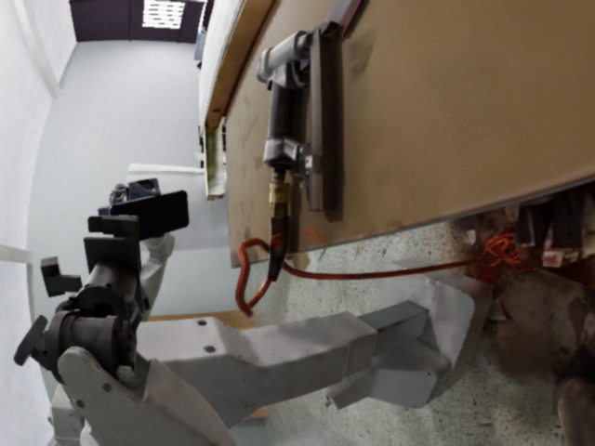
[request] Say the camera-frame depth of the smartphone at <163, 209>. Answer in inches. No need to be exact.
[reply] 19
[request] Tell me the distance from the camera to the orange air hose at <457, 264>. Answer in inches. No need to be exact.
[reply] 16
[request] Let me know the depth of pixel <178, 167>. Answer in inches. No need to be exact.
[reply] 81
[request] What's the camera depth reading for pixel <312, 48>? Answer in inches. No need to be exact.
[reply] 10
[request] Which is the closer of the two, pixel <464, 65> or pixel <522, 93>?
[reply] pixel <522, 93>
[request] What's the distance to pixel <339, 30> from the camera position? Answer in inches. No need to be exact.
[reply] 9
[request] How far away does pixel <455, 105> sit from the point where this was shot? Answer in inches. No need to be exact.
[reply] 5
